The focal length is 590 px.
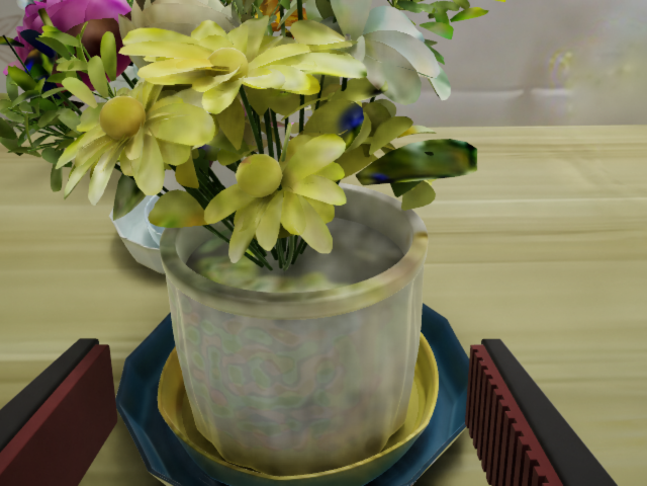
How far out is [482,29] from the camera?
0.557m

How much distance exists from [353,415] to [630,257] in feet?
0.785

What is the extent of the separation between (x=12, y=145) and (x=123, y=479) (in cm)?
12.7

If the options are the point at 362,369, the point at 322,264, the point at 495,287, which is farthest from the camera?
the point at 495,287

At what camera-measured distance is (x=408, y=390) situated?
0.208 metres

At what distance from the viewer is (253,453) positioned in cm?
19.5

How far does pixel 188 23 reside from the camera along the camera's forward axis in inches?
5.87

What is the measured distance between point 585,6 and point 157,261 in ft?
1.550

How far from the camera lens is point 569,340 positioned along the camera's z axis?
0.276 m

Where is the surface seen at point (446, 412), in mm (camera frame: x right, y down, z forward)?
(49, 67, 232)

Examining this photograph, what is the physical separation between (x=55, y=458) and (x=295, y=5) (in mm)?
122

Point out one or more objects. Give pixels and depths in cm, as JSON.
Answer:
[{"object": "ribbed flowerpot", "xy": [246, 269], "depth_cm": 19.8}]

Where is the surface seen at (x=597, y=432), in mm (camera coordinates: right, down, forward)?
(106, 73, 225)

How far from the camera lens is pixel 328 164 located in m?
0.127

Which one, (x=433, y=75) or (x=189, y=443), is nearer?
(x=433, y=75)

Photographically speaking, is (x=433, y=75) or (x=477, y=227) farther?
(x=477, y=227)

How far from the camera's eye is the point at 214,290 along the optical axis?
0.166 metres

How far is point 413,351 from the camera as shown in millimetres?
202
